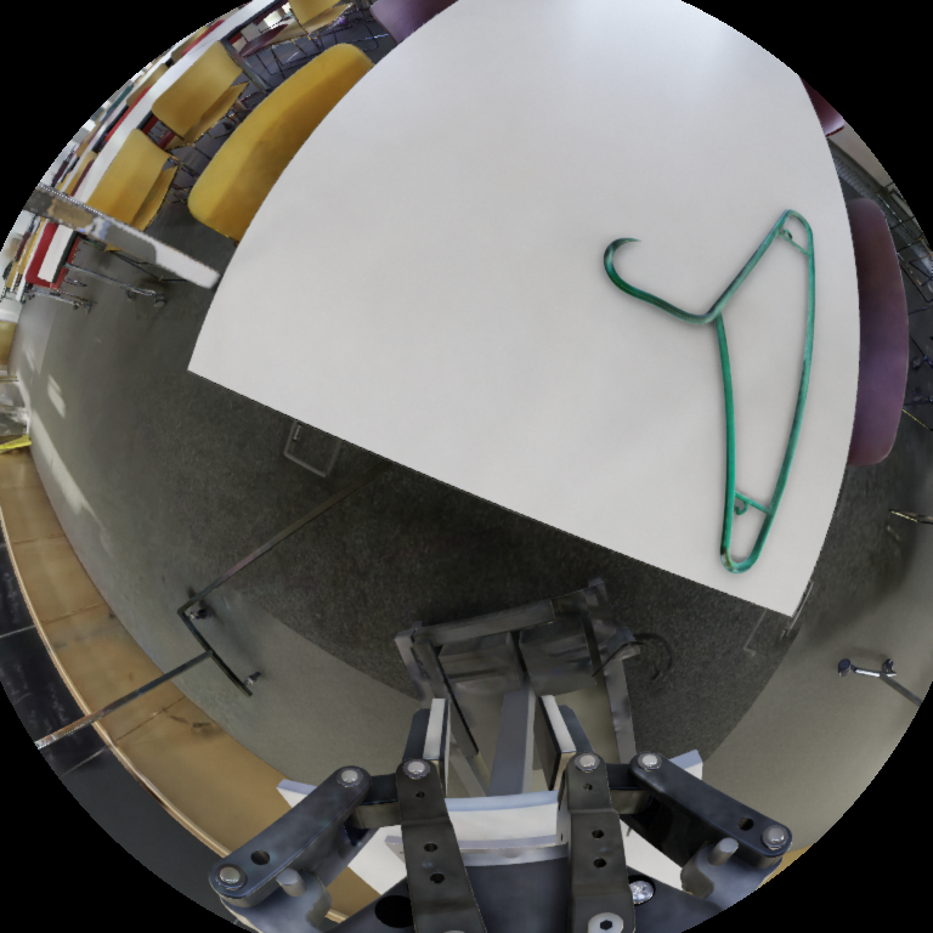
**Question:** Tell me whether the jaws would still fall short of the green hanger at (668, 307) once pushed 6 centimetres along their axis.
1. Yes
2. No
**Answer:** 1

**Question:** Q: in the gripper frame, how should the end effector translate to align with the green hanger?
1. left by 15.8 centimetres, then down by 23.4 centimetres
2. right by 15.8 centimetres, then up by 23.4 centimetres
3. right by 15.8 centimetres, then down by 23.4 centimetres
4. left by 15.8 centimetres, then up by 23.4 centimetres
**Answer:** 2

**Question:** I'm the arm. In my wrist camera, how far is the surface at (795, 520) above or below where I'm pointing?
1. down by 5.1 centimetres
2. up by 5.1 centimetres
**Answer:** 2

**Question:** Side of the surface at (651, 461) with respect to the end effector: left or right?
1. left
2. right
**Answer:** 2

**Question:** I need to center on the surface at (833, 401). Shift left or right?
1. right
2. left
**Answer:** 1

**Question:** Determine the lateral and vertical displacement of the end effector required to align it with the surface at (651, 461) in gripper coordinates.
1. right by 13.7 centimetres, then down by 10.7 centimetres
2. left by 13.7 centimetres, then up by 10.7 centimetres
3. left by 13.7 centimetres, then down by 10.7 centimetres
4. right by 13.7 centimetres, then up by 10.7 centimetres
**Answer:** 4

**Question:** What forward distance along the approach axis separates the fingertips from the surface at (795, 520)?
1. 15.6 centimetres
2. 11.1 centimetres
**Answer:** 2

